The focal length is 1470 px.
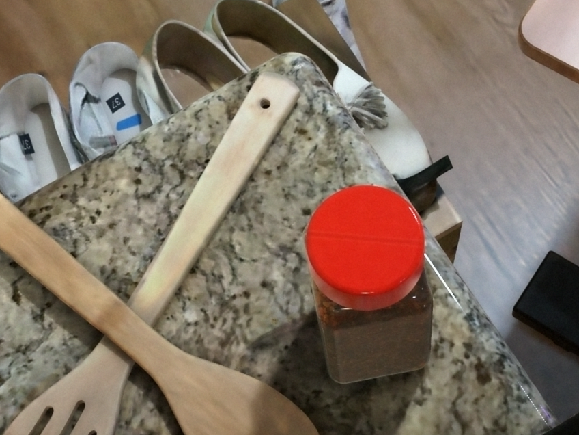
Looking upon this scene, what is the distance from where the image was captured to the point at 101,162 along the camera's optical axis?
0.871 m

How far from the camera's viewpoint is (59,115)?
1.282m

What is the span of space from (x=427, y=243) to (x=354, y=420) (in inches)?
4.38

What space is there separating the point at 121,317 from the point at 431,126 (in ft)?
3.367

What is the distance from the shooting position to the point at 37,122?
1.315m

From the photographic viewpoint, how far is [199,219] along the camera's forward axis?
84.3 centimetres

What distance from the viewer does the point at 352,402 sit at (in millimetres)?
805

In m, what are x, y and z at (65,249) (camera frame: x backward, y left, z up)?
(-0.851, 0.130, -0.018)

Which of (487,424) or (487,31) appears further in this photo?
(487,31)

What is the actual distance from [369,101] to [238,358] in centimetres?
47.7

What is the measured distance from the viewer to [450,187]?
1763 millimetres

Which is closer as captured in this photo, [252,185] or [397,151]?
[252,185]

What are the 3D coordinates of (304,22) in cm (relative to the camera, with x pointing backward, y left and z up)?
(-134.7, -1.4, 17.8)

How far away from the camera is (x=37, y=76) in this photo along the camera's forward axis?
1.285 metres

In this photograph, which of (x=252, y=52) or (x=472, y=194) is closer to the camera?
(x=252, y=52)

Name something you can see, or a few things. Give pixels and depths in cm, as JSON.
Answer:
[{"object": "black strip", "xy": [414, 180], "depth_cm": 123.1}, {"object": "wooden slotted spatula", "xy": [177, 262], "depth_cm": 83.5}]

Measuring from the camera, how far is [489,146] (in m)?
1.778

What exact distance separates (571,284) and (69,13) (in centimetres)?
73.4
